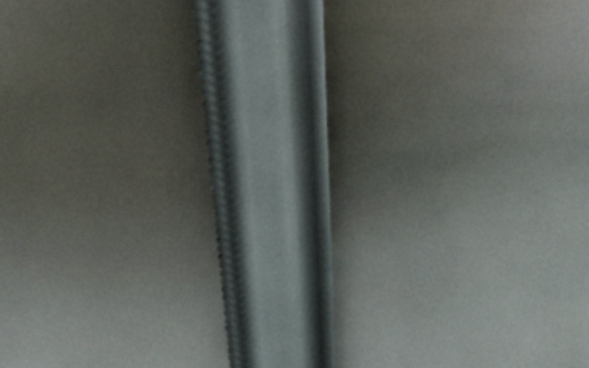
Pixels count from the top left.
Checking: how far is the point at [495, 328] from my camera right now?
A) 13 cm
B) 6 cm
A

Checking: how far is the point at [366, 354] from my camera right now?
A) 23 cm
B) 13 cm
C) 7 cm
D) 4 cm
B

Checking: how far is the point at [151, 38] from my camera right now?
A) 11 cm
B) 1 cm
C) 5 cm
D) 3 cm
A

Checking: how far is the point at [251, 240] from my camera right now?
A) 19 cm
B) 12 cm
B

